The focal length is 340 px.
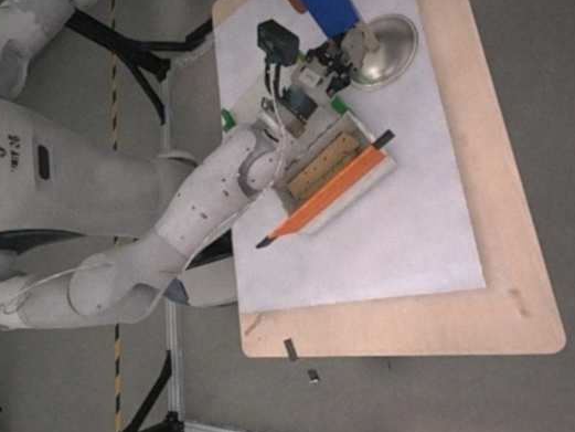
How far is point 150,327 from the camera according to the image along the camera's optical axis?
1957mm

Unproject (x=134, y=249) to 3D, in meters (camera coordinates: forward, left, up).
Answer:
(0.519, 0.239, -0.052)

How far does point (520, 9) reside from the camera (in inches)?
45.25

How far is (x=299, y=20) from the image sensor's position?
810mm

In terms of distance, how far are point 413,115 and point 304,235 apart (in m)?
0.308

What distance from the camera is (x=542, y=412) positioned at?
38.10 inches

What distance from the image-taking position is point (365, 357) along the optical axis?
4.114 ft

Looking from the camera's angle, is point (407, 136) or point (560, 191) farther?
point (560, 191)

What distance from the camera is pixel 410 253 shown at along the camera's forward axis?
59.9cm

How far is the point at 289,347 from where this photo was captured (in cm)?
72.1

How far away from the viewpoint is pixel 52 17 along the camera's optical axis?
28.63 inches

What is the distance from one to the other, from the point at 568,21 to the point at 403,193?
948 mm

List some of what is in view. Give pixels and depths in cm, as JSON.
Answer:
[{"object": "tan speckled slab", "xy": [347, 144], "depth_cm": 66.0}, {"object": "box", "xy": [326, 204], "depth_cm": 60.1}]

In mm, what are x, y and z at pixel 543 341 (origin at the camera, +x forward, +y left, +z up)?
(503, -369, -182)

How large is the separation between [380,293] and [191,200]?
370 mm

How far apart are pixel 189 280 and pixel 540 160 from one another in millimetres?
1240

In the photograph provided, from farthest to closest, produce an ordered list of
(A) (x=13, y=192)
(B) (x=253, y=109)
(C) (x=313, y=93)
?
(B) (x=253, y=109)
(A) (x=13, y=192)
(C) (x=313, y=93)

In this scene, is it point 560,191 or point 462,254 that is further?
point 560,191
